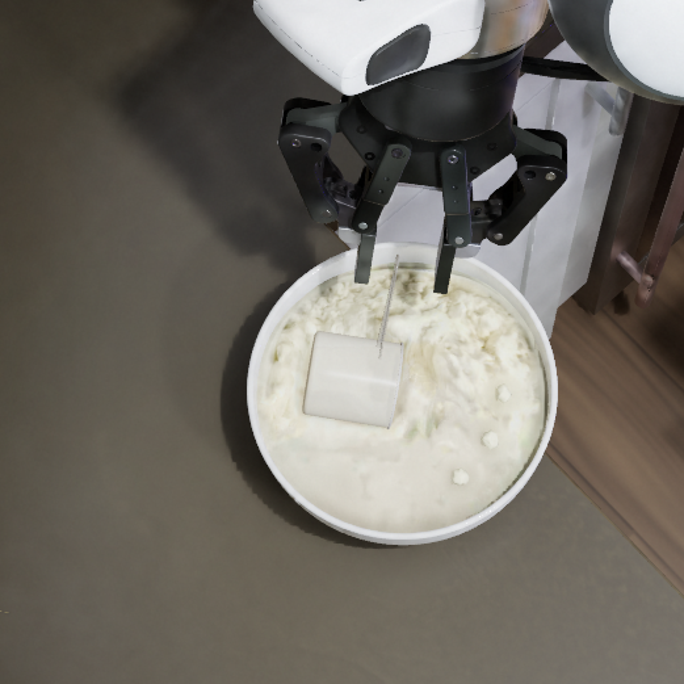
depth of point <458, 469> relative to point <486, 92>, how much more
Just about 16.6 cm.
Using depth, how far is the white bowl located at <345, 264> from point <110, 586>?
About 21.6 cm.
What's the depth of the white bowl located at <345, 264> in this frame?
96.7 cm.
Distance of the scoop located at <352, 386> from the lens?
About 92.0 cm from the camera.
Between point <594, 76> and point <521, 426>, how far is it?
About 18.9 cm.
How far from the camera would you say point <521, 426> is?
Point <521, 426> sits about 93.8 cm away.
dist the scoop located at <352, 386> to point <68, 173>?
Around 24.8 cm.
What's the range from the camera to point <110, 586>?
The depth is 98.0 cm.
